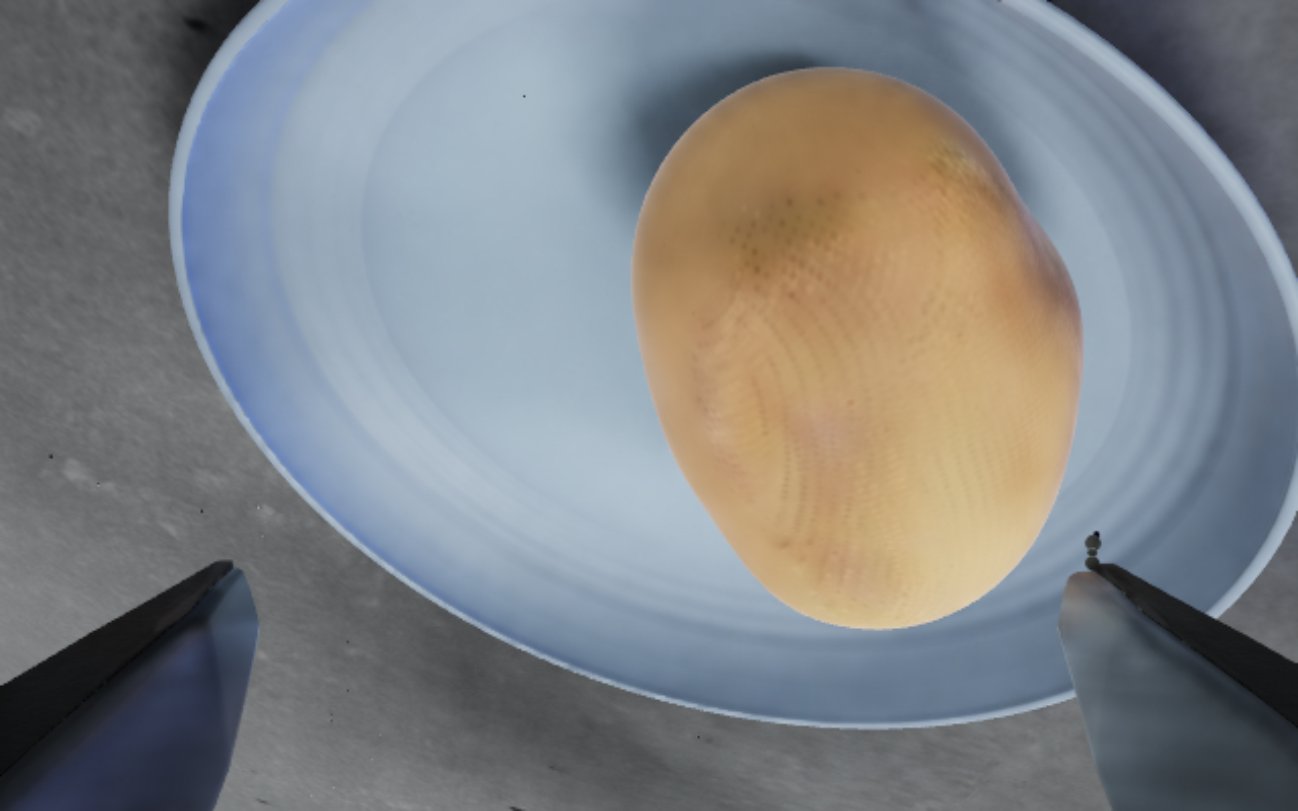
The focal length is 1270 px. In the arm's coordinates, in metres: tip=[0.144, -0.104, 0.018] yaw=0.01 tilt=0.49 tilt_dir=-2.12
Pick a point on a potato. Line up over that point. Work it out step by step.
Potato: pixel (814, 248)
Where the gripper would land: (752, 333)
Offset right in the image ~ 0.005 m
Offset up in the image ~ 0.010 m
Image right, in the arm's axes = (cos(yaw), sin(yaw)) = (cos(0.01), sin(0.01)) = (1.000, 0.010)
Image up, in the arm's axes = (-sin(yaw), cos(yaw)) = (-0.010, 1.000)
Move = offset right * image right + offset up * image up = 0.005 * (1.000, 0.010) + 0.010 * (-0.010, 1.000) = (0.005, 0.010) m
Goal = tip + move = (0.144, -0.104) + (0.005, 0.010) = (0.149, -0.094) m
Distance to move = sqrt(0.005**2 + 0.010**2) = 0.011 m
Lined up already (within 0.02 m)? 0.011 < 0.02, so yes
